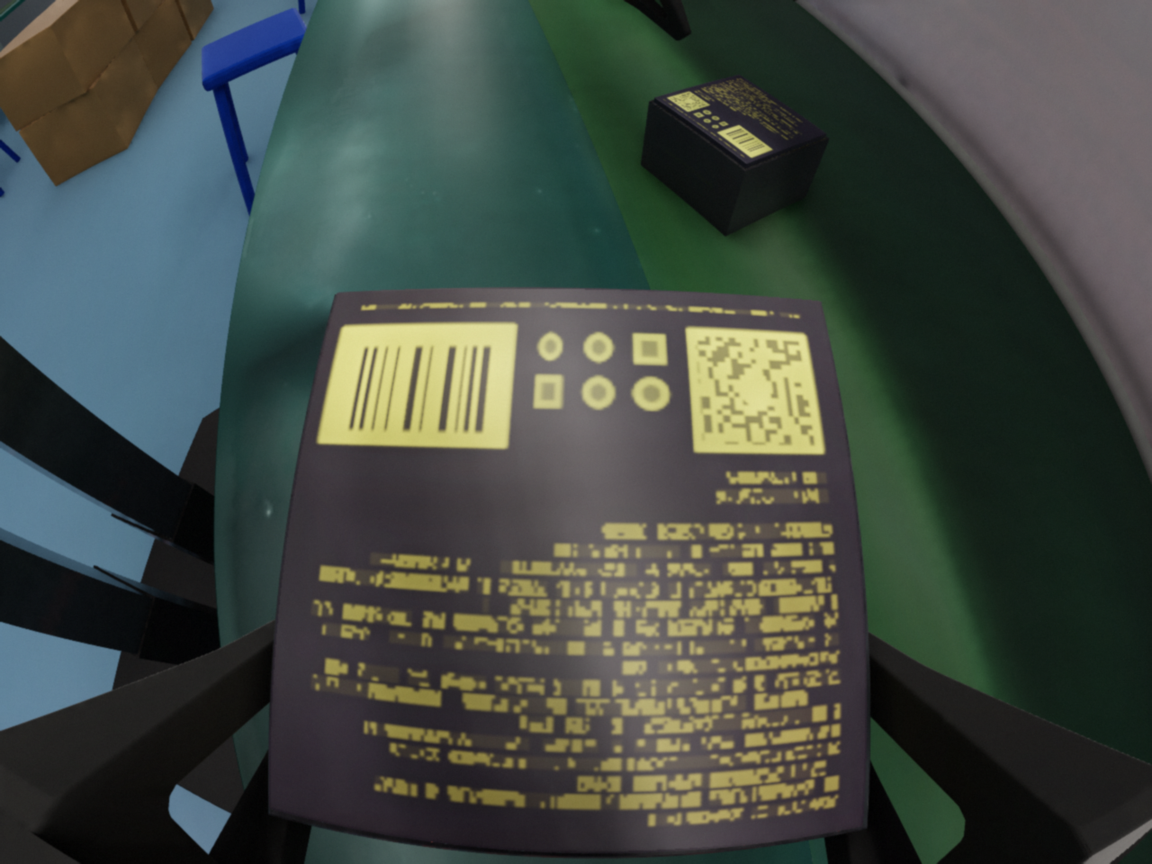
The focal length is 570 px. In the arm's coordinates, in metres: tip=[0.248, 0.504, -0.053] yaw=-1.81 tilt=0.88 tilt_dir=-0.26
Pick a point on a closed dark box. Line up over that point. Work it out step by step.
Closed dark box: at (709, 110)
Going straight down, the gripper lands at: (571, 637)
Error right in the picture ~ 0.089 m
Error up in the picture ~ 0.340 m
Picture right, in the arm's axes = (cos(yaw), sin(yaw)) = (cos(-1.81), sin(-1.81)) = (-0.237, -0.972)
Picture up, in the arm's axes = (-sin(yaw), cos(yaw)) = (0.972, -0.237)
Move = error right * picture right + error up * picture up = 0.089 * (-0.237, -0.972) + 0.340 * (0.972, -0.237) = (0.309, -0.167) m
Target = tip + move = (0.248, 0.504) + (0.309, -0.167) = (0.557, 0.337) m
Distance to move = sqrt(0.309**2 + (-0.167)**2) = 0.351 m
Lined up to begin with (within 0.02 m)? 0.351 >= 0.02, so no
